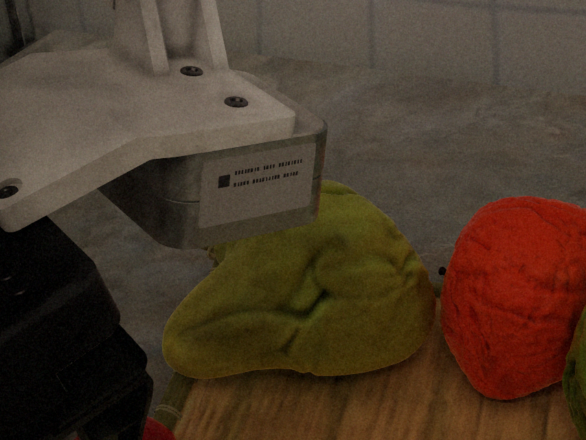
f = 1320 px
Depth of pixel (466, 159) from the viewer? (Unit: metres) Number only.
0.616
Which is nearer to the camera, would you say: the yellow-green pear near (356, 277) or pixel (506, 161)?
yellow-green pear near (356, 277)
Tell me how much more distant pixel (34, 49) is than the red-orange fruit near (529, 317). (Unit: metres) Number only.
0.377
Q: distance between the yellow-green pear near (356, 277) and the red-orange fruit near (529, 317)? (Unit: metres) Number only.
0.058
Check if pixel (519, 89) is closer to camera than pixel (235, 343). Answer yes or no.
No
